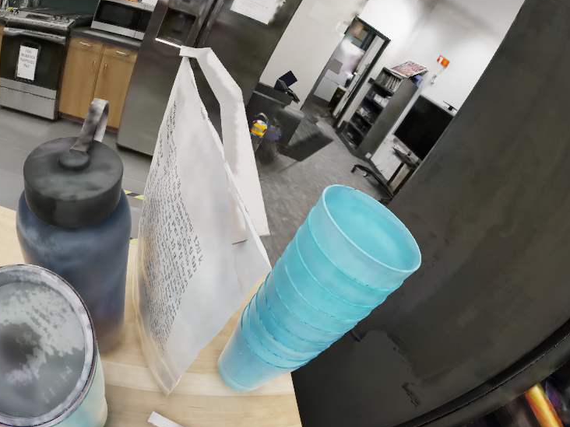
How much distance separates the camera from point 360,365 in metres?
0.54

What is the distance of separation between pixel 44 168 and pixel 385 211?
0.758ft

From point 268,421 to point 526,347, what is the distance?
395mm

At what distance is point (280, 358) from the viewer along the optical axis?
200 mm

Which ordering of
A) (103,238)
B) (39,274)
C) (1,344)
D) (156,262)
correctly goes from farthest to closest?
1. (156,262)
2. (103,238)
3. (39,274)
4. (1,344)

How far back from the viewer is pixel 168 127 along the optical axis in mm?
205

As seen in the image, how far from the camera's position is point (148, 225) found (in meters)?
0.21

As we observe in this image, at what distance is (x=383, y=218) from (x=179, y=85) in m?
0.19

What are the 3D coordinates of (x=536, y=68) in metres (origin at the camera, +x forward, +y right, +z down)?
(0.282, 0.411, -0.236)

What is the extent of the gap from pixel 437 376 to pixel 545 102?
0.50 m

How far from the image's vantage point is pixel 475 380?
341 mm

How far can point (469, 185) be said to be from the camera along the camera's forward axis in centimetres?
39.8

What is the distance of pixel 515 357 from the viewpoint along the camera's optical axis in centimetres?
29.5

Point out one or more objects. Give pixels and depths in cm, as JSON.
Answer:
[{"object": "teal tumbler", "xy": [84, 409], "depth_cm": 8.8}, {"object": "blue cup", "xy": [301, 325], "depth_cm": 17.4}]

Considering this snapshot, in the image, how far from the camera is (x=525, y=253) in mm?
313

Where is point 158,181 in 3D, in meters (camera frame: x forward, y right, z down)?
(0.205, -0.099, -0.025)

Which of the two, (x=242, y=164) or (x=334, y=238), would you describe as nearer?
(x=242, y=164)
